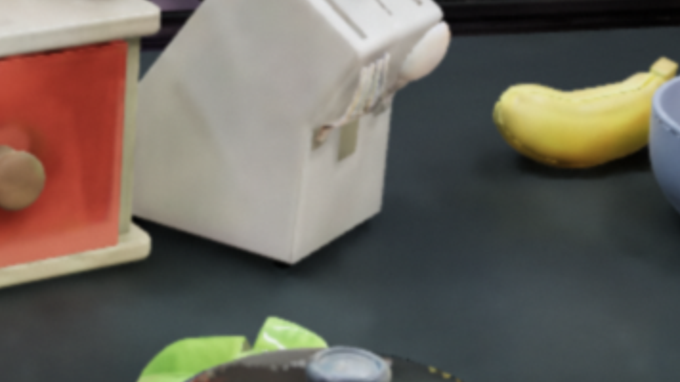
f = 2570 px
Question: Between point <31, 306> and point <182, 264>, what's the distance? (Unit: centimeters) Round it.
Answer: 8

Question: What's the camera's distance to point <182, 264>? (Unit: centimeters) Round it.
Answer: 107

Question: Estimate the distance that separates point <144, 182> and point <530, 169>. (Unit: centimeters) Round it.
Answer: 20

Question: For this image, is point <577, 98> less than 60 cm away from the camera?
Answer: No.

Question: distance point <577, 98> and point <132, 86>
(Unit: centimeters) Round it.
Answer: 24

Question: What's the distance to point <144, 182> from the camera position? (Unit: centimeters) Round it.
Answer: 109

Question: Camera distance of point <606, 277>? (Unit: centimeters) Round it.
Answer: 109

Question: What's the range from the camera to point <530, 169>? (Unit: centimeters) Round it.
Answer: 120

